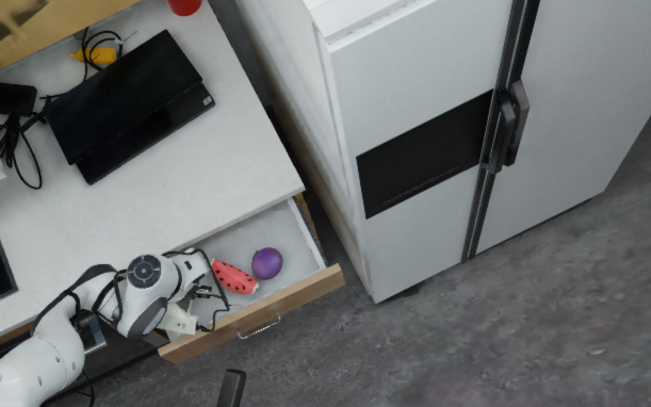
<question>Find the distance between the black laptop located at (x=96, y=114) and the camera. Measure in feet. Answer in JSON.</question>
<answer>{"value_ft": 6.6}</answer>
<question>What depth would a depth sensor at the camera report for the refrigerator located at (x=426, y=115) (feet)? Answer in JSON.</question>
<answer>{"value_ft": 5.0}</answer>
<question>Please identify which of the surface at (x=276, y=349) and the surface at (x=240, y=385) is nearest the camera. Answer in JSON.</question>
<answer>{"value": "surface at (x=240, y=385)"}</answer>
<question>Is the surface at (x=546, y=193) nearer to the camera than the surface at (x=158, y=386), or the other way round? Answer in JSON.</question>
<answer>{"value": "surface at (x=546, y=193)"}</answer>
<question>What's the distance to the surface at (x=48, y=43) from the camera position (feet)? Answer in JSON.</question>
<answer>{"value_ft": 5.2}</answer>
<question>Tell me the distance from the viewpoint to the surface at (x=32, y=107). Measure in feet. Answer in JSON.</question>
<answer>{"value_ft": 6.9}</answer>
